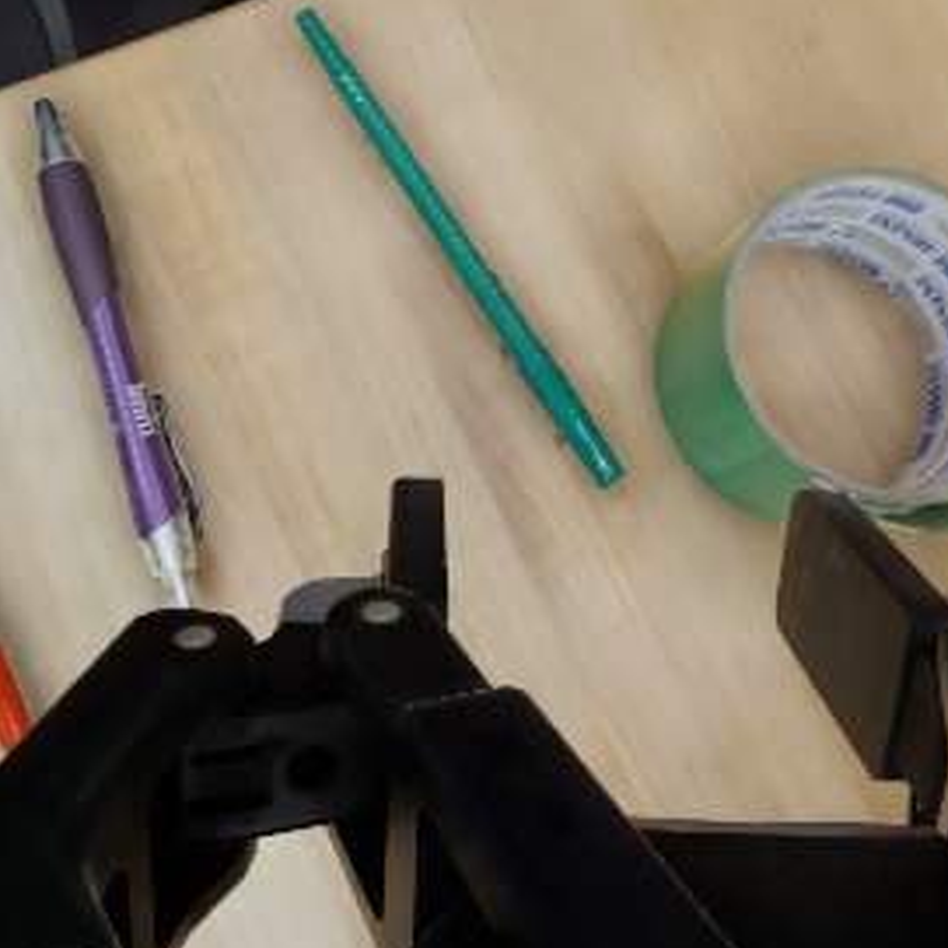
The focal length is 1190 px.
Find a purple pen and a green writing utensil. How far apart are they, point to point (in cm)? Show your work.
Purple pen: pixel (110, 344), depth ≈ 29.5 cm
Green writing utensil: pixel (505, 323), depth ≈ 31.3 cm
Gap in the image plane ≈ 10.0 cm
Depth gap = 31.3 − 29.5 = 1.8 cm
Straight-line distance = √(gap in the image plane² + depth gap²) = √(10.0² + 1.8²) = 10.2 cm
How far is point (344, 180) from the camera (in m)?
0.325
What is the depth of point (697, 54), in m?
0.345
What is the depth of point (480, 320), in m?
0.321
